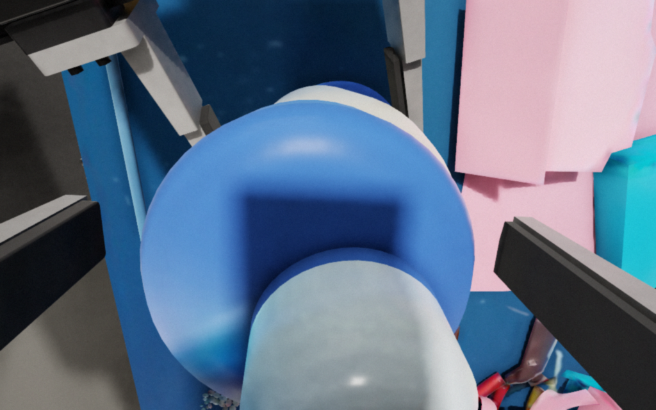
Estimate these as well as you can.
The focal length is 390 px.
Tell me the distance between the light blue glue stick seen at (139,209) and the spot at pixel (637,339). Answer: ~26.9 cm
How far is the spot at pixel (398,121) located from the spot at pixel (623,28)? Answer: ~20.2 cm
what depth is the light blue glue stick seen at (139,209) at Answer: ~26.0 cm
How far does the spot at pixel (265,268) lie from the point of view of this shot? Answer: ~6.3 cm
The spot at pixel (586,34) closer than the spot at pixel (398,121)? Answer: no
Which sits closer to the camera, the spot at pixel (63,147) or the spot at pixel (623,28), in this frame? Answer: the spot at pixel (623,28)
